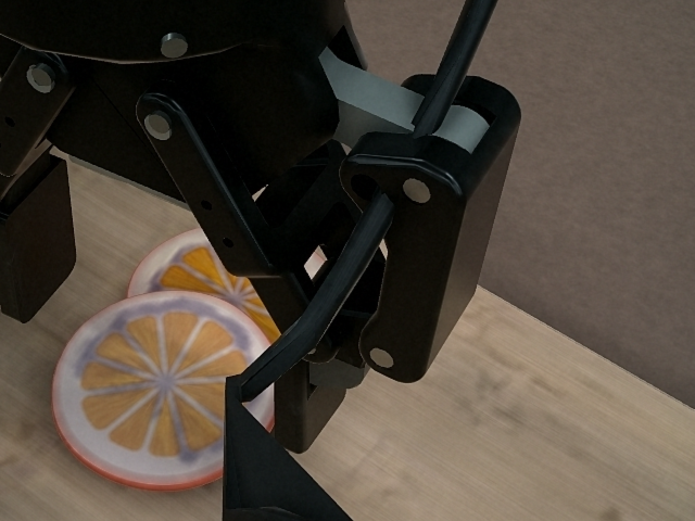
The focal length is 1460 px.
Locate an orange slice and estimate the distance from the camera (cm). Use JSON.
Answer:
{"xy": [167, 355], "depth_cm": 35.8}

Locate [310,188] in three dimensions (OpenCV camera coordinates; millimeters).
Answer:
(-7, -14, 283)

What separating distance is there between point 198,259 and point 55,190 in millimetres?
60

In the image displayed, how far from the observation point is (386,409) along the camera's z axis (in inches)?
14.19

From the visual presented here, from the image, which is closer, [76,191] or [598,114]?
[76,191]

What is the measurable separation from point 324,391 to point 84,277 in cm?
9.3

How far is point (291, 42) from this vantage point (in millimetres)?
240

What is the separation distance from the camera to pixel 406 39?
483 mm

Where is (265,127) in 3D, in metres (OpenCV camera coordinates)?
(-0.014, -0.023, 0.255)

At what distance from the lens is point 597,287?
41.5cm

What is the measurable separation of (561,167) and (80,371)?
0.555 ft

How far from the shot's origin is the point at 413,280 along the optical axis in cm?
26.1

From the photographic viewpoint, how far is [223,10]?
225mm

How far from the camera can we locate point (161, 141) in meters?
0.262

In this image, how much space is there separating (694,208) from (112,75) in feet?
0.748

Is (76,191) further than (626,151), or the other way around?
(626,151)

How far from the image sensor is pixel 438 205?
0.245m

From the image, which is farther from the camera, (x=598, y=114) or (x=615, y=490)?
(x=598, y=114)
